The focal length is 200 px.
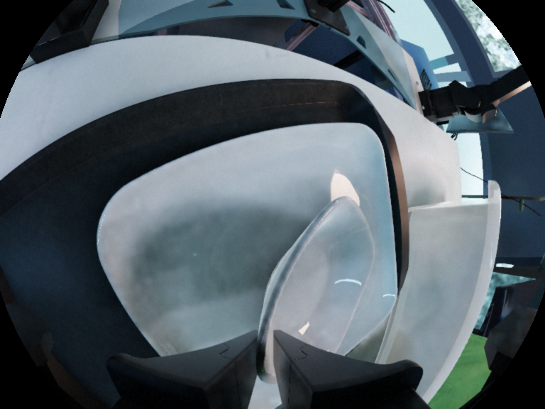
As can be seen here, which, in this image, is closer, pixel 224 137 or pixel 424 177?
pixel 224 137

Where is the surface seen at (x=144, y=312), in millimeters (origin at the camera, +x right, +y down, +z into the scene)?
(-74, 62, 85)

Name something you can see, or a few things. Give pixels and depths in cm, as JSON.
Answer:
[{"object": "white dish", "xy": [342, 253], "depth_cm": 15.4}]

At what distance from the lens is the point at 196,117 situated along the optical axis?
4.42 inches

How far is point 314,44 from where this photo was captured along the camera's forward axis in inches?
43.45

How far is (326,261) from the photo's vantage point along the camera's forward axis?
0.151 meters

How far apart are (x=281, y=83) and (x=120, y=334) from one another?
0.220 metres

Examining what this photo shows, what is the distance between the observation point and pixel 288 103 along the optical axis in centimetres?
14.4

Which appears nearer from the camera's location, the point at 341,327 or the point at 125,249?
the point at 125,249

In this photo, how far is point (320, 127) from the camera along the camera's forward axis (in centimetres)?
13.2

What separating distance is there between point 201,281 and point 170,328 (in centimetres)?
4.1

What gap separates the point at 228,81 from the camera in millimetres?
126

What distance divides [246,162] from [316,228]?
0.203ft

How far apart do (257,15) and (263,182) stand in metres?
0.182

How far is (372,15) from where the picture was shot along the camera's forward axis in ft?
0.994

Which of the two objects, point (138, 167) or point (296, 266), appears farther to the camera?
point (296, 266)

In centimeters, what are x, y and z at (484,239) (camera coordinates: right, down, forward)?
(25.0, 4.1, 13.2)

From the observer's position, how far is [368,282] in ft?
0.630
